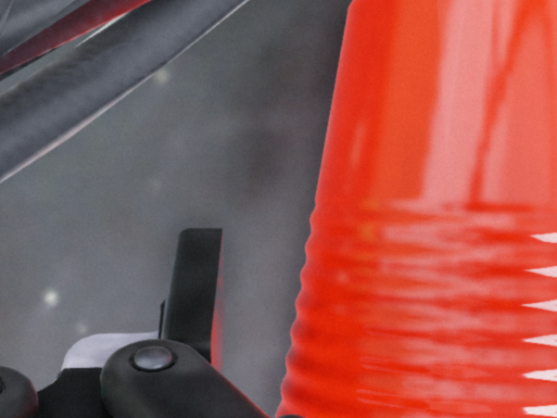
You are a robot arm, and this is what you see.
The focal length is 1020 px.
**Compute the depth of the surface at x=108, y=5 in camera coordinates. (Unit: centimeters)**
The surface at x=108, y=5 sits about 6.2 cm away.

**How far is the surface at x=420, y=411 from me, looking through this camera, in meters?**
Roughly 0.132 m from the viewpoint.

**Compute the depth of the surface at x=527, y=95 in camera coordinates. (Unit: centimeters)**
Its depth is about 13.5 cm.

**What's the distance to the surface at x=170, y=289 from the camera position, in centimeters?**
The surface at x=170, y=289 sits about 14.1 cm away.

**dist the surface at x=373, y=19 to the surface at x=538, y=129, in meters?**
About 0.030 m, straight-line.

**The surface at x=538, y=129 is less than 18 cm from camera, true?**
yes

